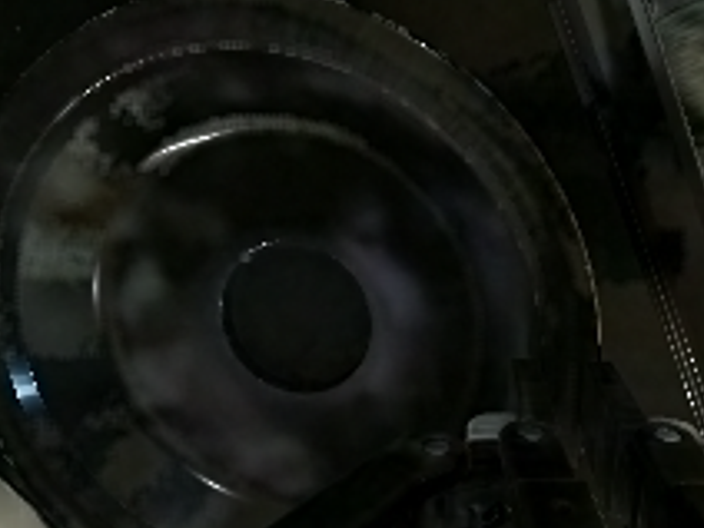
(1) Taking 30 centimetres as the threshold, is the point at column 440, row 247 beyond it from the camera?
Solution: No.
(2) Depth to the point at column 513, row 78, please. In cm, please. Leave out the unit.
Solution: 21.9
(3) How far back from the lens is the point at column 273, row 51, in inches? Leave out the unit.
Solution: 6.5
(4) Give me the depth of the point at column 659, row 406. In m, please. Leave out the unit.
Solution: 0.228
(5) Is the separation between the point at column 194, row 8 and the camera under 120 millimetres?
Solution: No.
